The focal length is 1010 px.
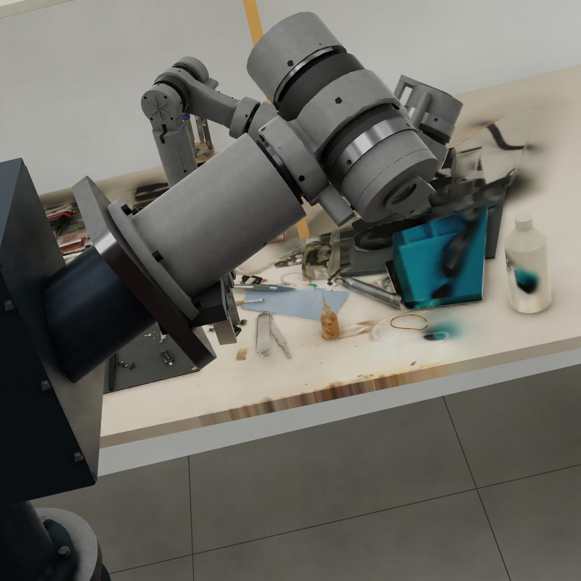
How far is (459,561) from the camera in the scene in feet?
6.360

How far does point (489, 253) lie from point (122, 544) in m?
1.117

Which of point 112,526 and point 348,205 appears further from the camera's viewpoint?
point 112,526

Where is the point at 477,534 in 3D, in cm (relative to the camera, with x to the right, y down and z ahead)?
(36.6, 47.8, 198.1)

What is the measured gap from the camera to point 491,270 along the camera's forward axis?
56.42 inches

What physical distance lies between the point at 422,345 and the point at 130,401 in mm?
397

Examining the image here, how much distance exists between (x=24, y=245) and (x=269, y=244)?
0.872m

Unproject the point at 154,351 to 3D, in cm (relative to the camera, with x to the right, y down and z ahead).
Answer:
(-19.3, 8.7, 143.9)

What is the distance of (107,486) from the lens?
7.573ft

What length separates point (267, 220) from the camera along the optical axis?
778mm

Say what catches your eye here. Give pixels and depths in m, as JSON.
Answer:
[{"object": "grey screwdriver", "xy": [395, 299], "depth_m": 1.403}, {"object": "white bottle", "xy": [525, 282], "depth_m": 1.309}, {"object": "amber flux bottle", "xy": [333, 328], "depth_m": 1.369}, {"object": "teal tray", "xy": [449, 251], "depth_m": 1.454}]

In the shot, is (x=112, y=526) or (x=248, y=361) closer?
(x=248, y=361)

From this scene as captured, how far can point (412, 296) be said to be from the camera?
139.2 centimetres

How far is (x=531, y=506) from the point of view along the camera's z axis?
6.592 ft

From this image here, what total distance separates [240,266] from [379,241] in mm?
221

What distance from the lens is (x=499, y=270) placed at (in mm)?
1430

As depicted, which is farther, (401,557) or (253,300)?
(401,557)

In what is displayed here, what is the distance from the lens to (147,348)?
1.448m
